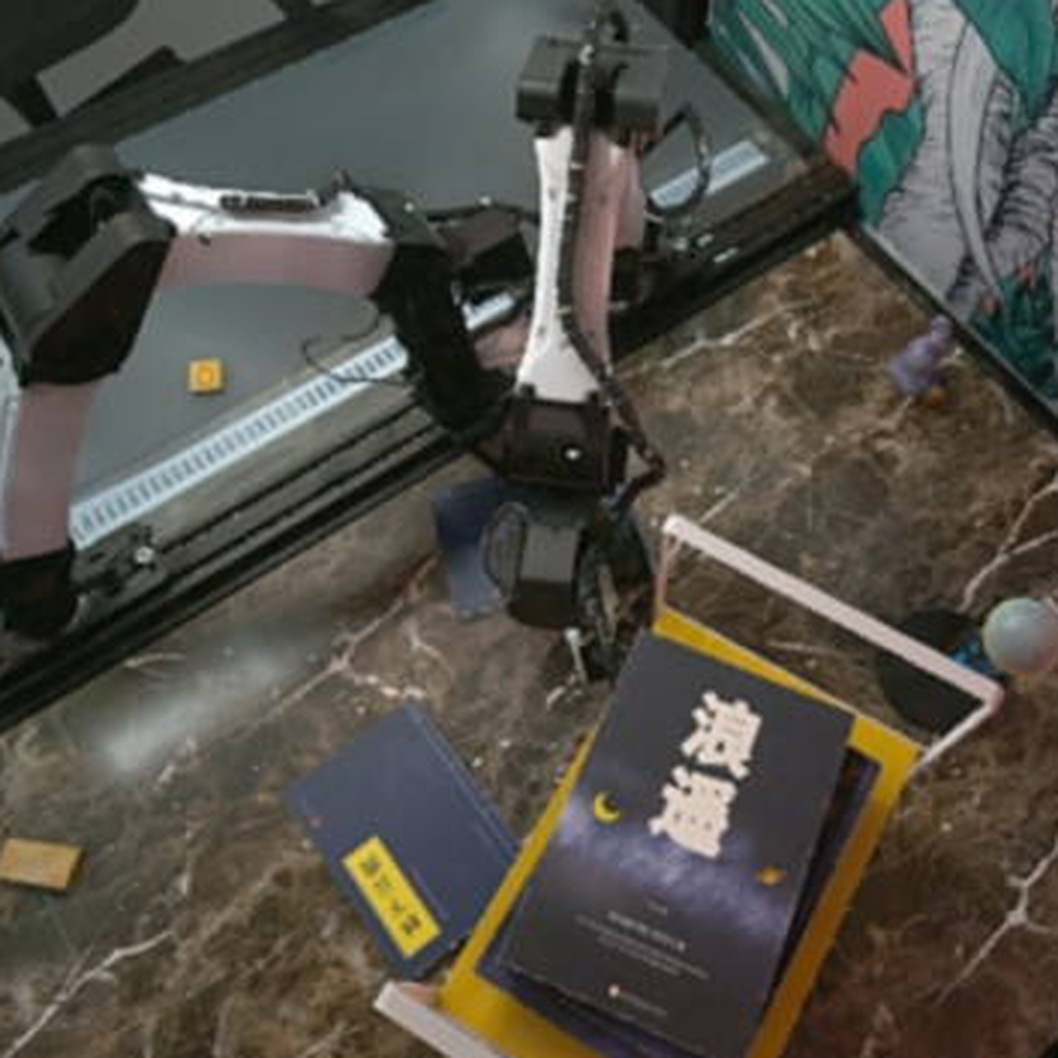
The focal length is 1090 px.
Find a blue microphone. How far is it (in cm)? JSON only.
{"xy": [1035, 632], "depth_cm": 71.4}
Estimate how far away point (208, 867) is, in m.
0.875
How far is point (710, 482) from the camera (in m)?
1.050
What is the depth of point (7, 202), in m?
1.172
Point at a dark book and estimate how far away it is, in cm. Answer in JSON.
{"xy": [644, 897], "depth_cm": 62.0}
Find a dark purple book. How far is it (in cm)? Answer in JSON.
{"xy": [861, 767], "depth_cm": 67.1}
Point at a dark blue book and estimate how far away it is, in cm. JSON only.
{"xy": [389, 791], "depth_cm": 89.8}
